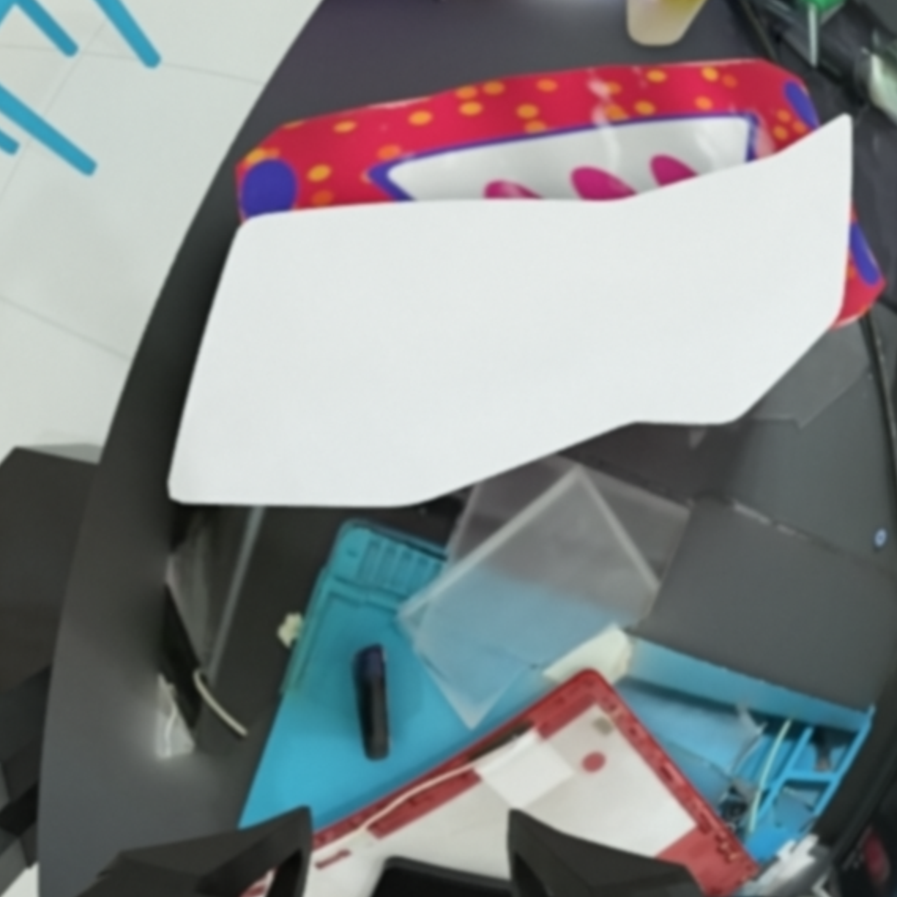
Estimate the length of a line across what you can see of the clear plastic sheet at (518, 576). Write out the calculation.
Physical span ≈ 11.0 cm
Endpoints: (411, 646), (648, 492)
Span in pixels = √((648 − 411)² + (646 − 492)²) = 283 px
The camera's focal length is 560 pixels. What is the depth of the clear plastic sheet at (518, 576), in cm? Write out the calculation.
Distance from the camera = focal length × physical span ÷ span in pixels = 560 × 11.0 ÷ 283 = 21.8 cm
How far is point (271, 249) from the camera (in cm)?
10.9
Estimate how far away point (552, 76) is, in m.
0.129
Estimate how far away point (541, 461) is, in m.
0.207
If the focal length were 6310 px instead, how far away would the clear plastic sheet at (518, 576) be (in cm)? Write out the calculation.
Distance from the camera = focal length × physical span ÷ span in pixels = 6310 × 11.0 ÷ 283 = 245.3 cm
